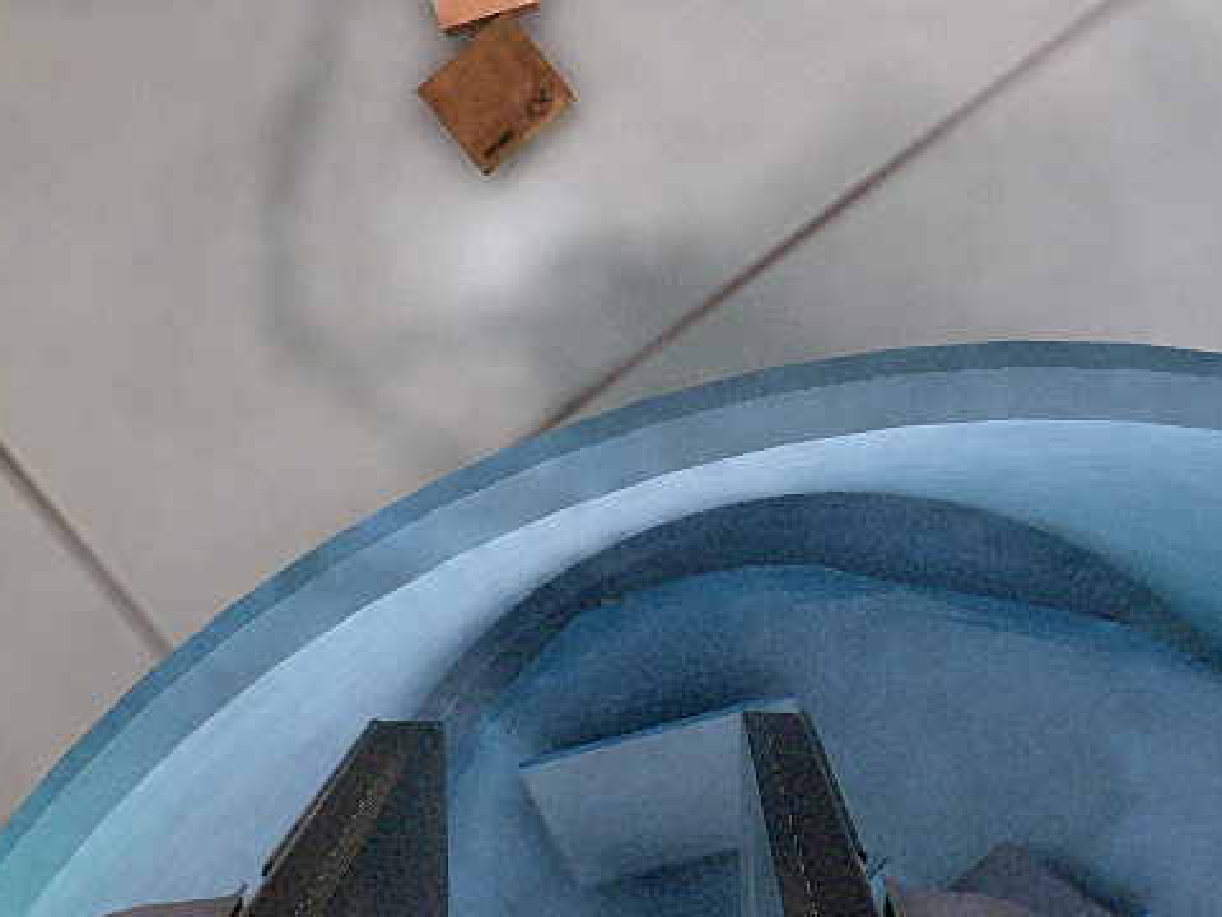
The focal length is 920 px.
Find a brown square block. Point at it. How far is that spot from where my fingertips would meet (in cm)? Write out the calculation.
Where the fingertips would meet: pixel (593, 812), depth ≈ 9.0 cm
Brown square block: pixel (505, 110), depth ≈ 21.3 cm
Forward = object depth - fingertip depth = 21.3 - 9.0 = 12.3 cm
Right of the fingertips ≈ -3.0 cm
Down from the fingertips ≈ -11.6 cm
Distance = sqrt(forward^2 + right^2 + down^2) = sqrt(12.3^2 + (-3.0)^2 + (-11.6)^2) = 17.2 cm
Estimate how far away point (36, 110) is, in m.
0.22
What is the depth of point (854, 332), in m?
0.23
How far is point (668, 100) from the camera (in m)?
0.22
